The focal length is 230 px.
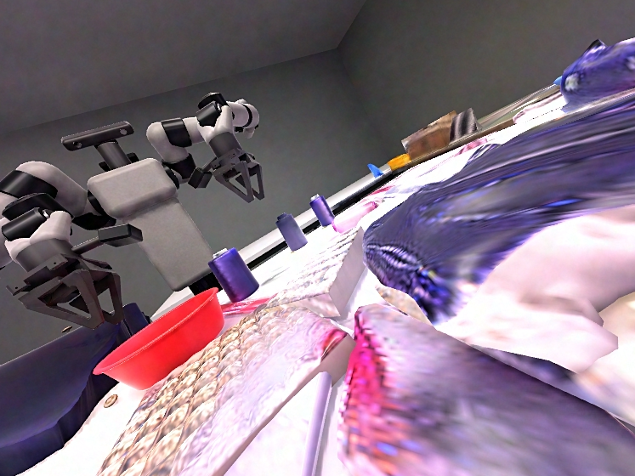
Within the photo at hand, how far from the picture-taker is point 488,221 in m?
0.114

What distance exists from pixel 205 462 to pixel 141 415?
0.423ft

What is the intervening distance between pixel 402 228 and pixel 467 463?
12.8 cm

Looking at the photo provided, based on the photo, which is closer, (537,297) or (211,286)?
(537,297)

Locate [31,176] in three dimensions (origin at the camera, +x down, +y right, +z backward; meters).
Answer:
(-0.147, -0.682, -0.556)

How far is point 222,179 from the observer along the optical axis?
45.5 cm

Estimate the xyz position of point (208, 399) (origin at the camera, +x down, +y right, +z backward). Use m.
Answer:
(0.114, -0.076, -0.163)

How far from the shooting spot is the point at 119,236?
35.3 cm

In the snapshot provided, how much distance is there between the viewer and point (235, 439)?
11.5cm

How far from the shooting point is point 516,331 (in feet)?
0.262

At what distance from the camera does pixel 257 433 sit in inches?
4.57

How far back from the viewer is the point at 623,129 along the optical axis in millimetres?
114

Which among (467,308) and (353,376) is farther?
(353,376)

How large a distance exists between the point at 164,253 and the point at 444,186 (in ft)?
2.691

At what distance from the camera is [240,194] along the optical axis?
47.3 centimetres

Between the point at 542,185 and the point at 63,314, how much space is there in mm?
500

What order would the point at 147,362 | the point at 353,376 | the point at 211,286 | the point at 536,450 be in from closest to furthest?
the point at 536,450, the point at 353,376, the point at 147,362, the point at 211,286

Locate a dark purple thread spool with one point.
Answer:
(234, 288)
